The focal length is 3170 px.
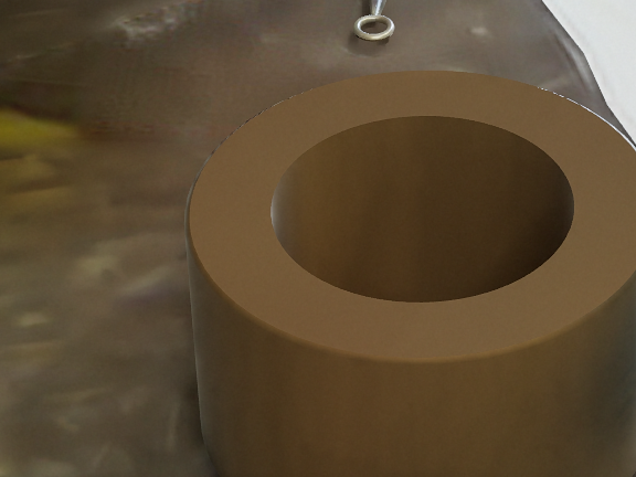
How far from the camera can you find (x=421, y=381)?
1.750 feet

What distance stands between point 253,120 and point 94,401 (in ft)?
0.204

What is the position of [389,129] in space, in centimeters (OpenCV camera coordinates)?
(1.3, -2.0, 58.6)

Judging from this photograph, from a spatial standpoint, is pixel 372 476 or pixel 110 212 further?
pixel 110 212

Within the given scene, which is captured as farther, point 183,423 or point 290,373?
point 183,423

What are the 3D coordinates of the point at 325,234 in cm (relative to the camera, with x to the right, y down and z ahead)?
(0.1, -0.1, 59.3)

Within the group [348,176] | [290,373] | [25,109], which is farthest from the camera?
[25,109]

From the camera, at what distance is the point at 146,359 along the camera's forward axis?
1.996 feet

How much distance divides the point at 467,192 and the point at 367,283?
0.028 m

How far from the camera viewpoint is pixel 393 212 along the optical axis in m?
0.598

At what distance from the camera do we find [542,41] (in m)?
0.686

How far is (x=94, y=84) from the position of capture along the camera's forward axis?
680mm

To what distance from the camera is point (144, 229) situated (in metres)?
0.640

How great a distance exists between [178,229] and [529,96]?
8.8 cm

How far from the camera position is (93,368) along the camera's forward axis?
607 millimetres

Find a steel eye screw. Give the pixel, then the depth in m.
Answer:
(374, 3), 0.695 m

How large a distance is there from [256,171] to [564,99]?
2.36 inches

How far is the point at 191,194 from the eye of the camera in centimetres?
56.9
